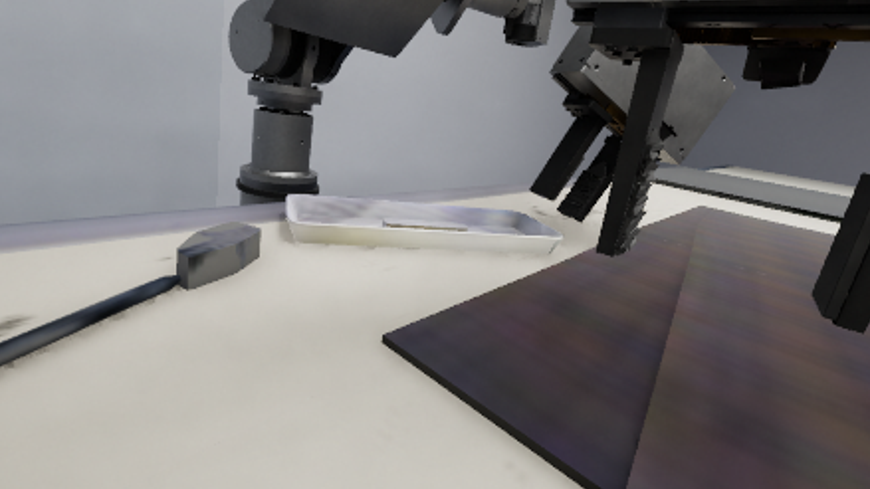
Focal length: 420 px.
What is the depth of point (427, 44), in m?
1.823
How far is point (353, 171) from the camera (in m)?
1.719
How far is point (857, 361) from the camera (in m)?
0.229
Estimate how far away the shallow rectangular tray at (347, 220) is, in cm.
35.2
